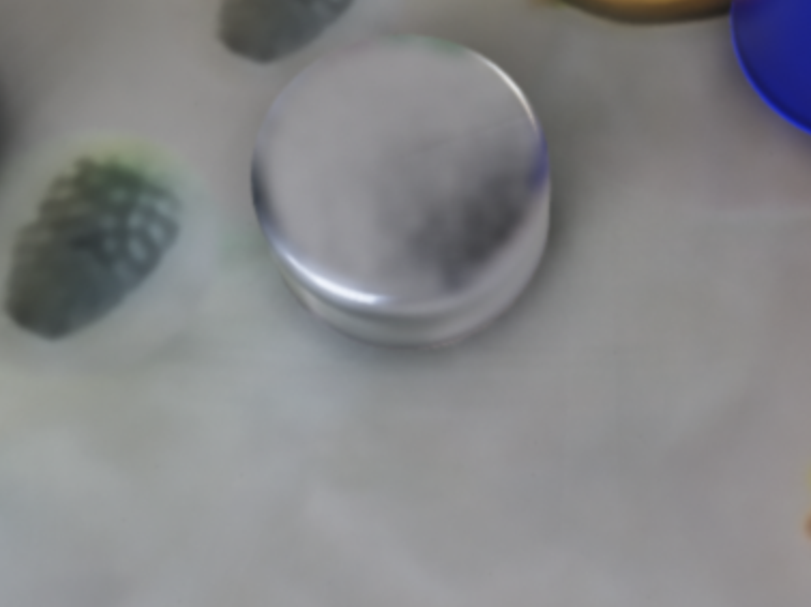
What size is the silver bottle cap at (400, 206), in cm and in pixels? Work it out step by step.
Real size: about 7.4 cm
Endpoints: (400, 34), (400, 349)
Apparent size = 349 - 34 = 315 px
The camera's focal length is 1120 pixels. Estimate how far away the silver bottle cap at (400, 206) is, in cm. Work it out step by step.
Depth = focal length * real size / apparent size = 1120 * 7.4 / 315 = 26.3 cm
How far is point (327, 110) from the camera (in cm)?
25.7
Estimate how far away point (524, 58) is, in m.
0.30
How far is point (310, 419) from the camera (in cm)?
26.4
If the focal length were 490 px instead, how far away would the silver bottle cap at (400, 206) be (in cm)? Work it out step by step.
Depth = focal length * real size / apparent size = 490 * 7.4 / 315 = 11.5 cm
